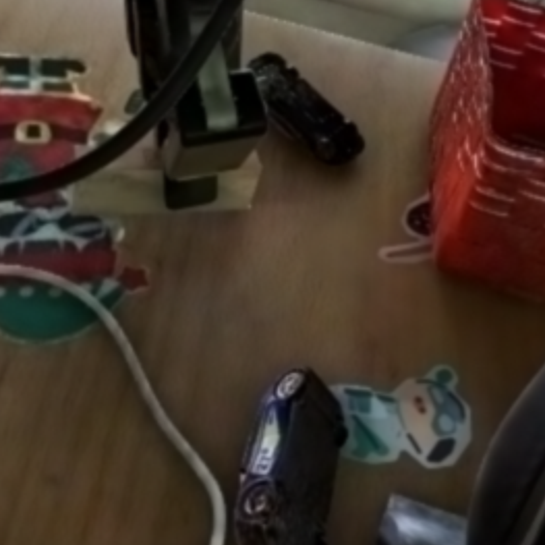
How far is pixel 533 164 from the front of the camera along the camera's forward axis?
0.318 meters

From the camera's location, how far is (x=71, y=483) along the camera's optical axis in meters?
0.286

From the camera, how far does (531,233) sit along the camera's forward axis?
1.145 feet

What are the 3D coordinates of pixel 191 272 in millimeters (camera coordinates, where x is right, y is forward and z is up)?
(-33, 349, 1)

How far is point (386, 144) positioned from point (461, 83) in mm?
60

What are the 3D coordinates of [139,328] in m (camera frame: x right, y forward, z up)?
(-0.050, 0.327, -0.020)

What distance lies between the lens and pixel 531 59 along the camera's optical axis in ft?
1.370

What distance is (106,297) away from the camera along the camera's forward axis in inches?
13.08

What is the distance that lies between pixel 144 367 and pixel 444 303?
5.34 inches

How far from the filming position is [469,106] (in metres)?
0.361

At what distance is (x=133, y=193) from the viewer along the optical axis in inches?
13.32

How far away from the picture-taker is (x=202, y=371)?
0.321 metres

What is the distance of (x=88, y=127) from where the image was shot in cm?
38.8

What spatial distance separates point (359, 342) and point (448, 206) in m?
0.077

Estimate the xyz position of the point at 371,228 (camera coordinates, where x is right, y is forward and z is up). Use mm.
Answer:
(47, 389, 21)

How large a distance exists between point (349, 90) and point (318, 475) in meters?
0.243

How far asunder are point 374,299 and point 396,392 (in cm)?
4.5
